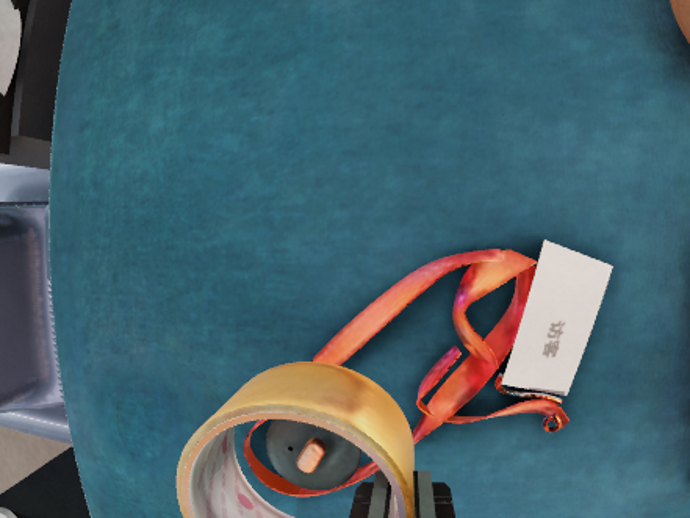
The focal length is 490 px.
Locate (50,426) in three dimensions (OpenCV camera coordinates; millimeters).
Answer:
(-535, 294, 733)

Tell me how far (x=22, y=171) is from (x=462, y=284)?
802 mm

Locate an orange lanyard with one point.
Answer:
(568, 316)

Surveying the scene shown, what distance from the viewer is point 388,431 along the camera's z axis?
170 millimetres

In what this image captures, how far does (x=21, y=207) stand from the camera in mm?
488

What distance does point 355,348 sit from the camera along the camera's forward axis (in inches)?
11.38

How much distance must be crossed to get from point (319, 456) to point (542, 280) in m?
0.170

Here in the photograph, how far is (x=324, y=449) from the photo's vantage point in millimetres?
284

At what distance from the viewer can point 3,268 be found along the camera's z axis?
0.447 metres

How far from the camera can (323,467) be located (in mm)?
292

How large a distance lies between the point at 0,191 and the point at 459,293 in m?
0.851

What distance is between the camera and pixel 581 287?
0.848 ft

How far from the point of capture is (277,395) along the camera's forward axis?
16.6 centimetres

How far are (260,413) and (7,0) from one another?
402mm

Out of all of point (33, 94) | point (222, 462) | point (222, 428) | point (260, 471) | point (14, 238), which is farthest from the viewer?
point (14, 238)

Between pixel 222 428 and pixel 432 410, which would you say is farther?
pixel 432 410

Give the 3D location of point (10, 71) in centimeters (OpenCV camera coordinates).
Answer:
(-27.7, -14.7, 31.3)

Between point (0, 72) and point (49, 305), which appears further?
point (49, 305)
